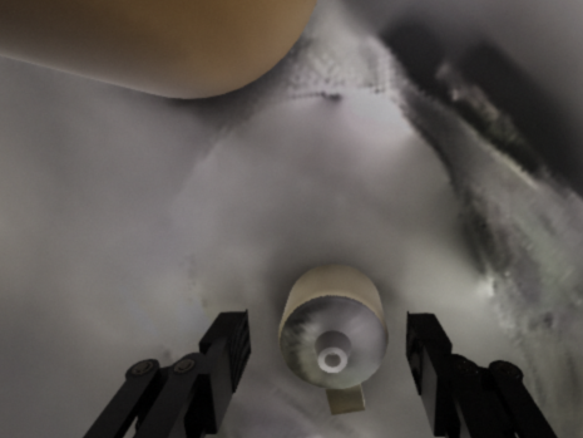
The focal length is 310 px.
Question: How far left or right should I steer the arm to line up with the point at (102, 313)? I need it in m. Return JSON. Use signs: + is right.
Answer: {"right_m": -0.092}

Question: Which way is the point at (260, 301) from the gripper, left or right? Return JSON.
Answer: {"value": "left"}

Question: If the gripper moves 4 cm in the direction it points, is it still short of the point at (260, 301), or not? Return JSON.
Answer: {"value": false}

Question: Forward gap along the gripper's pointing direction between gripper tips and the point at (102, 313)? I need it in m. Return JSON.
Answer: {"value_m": 0.017}

